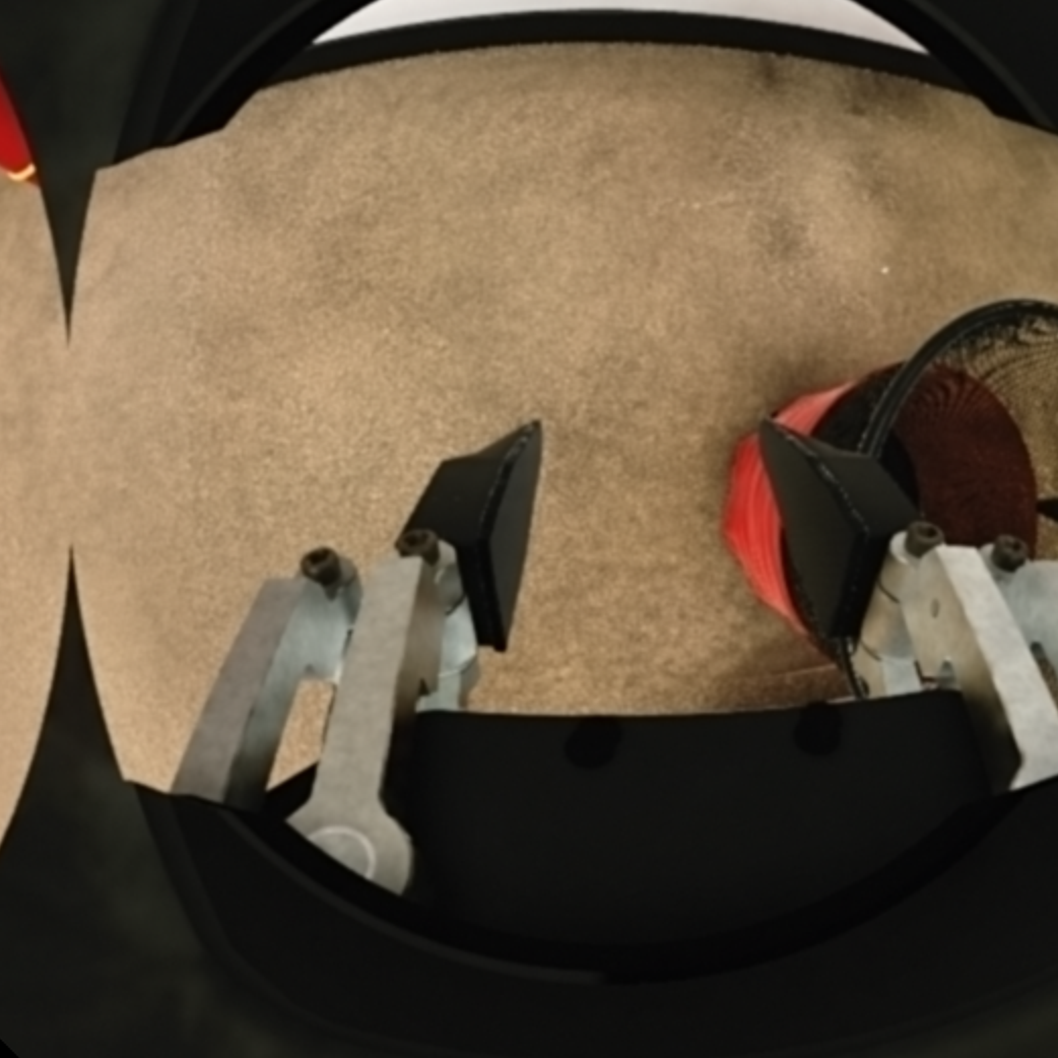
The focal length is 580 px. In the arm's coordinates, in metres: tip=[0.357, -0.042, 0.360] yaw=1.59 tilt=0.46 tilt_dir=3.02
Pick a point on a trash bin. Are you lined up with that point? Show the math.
Trash bin: at (955, 429)
Where the gripper would land: (600, 450)
Error right in the picture: about 0.268 m
Error up in the picture: about 0.014 m
Picture right, in the arm's axes = (cos(yaw), sin(yaw)) = (cos(1.59), sin(1.59)) = (-0.019, 1.000)
Picture up, in the arm's axes = (-sin(yaw), cos(yaw)) = (-1.000, -0.019)
Move = error right * picture right + error up * picture up = 0.268 * (-0.019, 1.000) + 0.014 * (-1.000, -0.019) = (-0.019, 0.268) m
Goal = tip + move = (0.357, -0.042) + (-0.019, 0.268) = (0.338, 0.226) m
Distance to move = sqrt((-0.019)^2 + 0.268^2) = 0.269 m
Lined up (within 0.02 m)? 0.269 >= 0.02, so no
